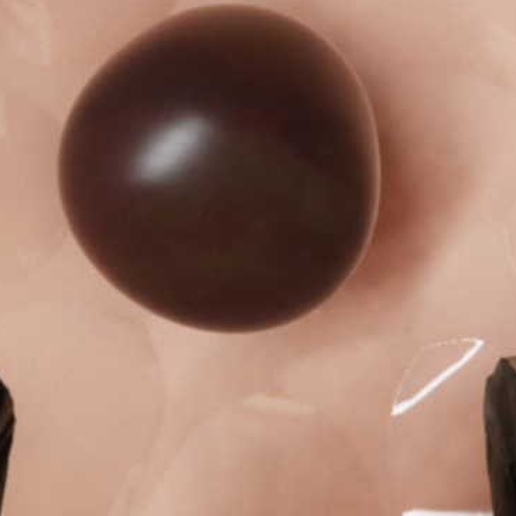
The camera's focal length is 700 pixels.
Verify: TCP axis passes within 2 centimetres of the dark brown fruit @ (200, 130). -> No
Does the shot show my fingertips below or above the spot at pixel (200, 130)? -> The fingertips appear below the spot at pixel (200, 130) in the shot.
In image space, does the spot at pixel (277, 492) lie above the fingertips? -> No.
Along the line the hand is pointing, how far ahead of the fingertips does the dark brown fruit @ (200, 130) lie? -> 2.2 centimetres ahead.
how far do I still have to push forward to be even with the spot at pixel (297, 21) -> About 5.4 centimetres.
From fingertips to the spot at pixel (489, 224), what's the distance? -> The spot at pixel (489, 224) is 8.4 centimetres away.
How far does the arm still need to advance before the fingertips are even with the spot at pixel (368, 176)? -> I'd say 2.8 centimetres.
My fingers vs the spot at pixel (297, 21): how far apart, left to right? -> It comes to 0.9 centimetres right.
